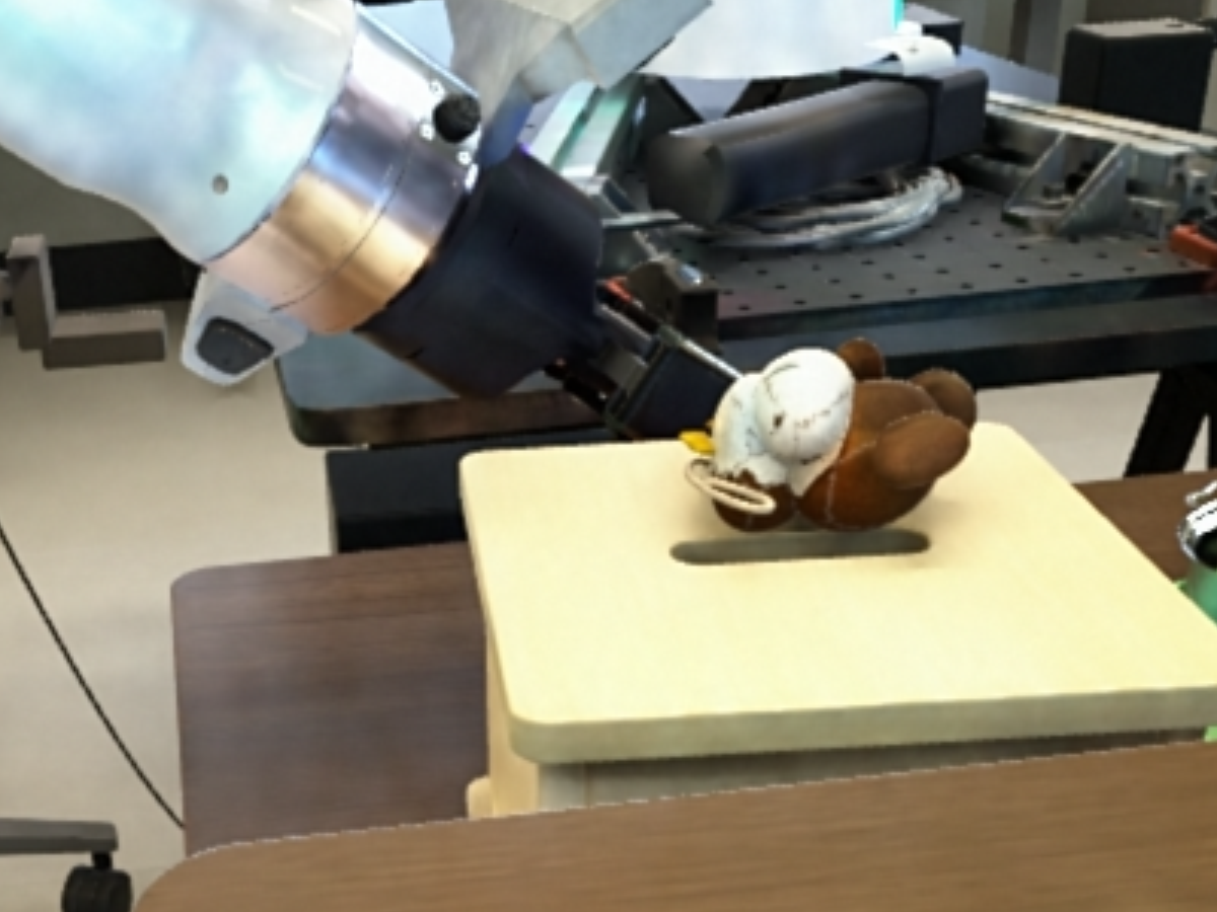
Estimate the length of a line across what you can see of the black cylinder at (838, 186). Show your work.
Actual size ≈ 7.9 cm
Endpoints: (801, 100), (863, 243)
Size in pixels = √((863 − 801)² + (243 − 100)²) = 156 px
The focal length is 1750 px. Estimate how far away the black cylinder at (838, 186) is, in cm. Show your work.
Distance = focal length × actual size ÷ size in pixels = 1750 × 7.9 ÷ 156 = 88.6 cm
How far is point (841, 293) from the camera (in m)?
0.777
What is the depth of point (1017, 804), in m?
0.274
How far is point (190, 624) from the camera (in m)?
0.640
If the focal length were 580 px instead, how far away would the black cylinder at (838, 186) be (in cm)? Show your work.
Distance = focal length × actual size ÷ size in pixels = 580 × 7.9 ÷ 156 = 29.4 cm
